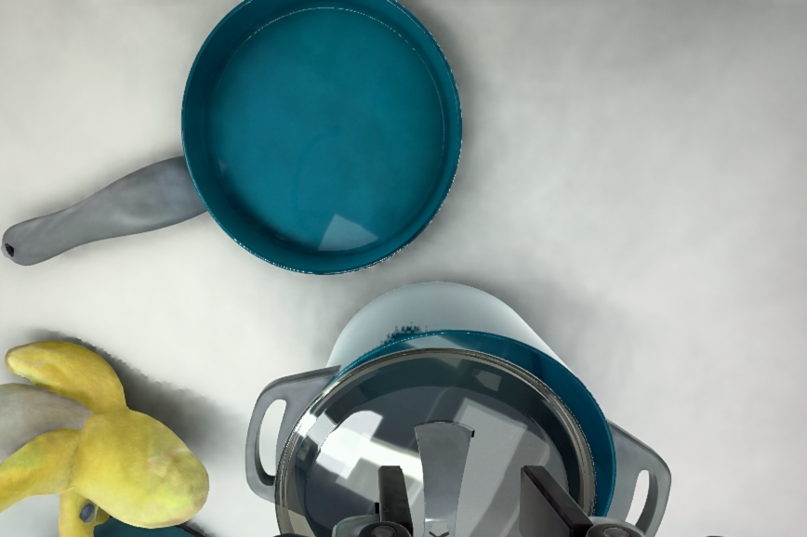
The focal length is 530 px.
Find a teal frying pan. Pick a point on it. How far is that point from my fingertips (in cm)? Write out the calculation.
Where the fingertips would meet: pixel (459, 493), depth: about 16.1 cm
Teal frying pan: pixel (331, 119), depth: about 23.3 cm
Ahead = object depth - fingertip depth = 23.3 - 16.1 = 7.2 cm
Right of the fingertips: about -4.1 cm
Down from the fingertips: about -13.7 cm
Distance = sqrt(ahead^2 + right^2 + down^2) = sqrt(7.2^2 + (-4.1)^2 + (-13.7)^2) = 16.0 cm
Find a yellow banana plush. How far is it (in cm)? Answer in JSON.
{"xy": [83, 418], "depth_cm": 24.7}
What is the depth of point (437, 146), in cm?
23.2
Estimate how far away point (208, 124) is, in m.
0.238
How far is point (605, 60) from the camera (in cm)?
22.2
